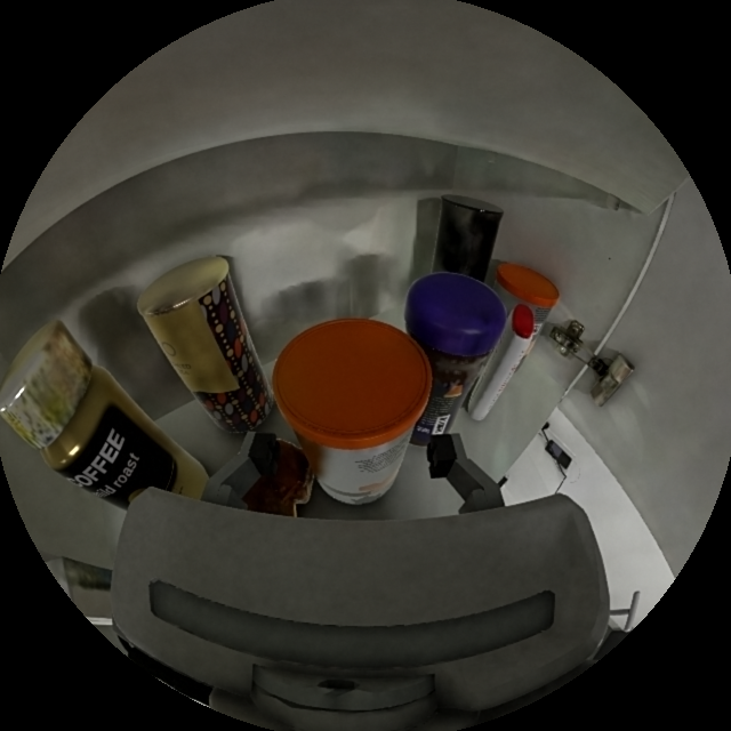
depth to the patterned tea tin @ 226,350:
17.2 centimeters.
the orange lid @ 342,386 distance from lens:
11.4 centimeters.
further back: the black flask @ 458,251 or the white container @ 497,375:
The black flask.
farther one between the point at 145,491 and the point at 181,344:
The point at 181,344.
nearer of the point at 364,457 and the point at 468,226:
The point at 364,457.
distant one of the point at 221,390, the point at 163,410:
The point at 163,410.
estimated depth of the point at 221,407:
20.0 centimeters.
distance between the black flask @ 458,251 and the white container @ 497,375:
13.5 centimeters.
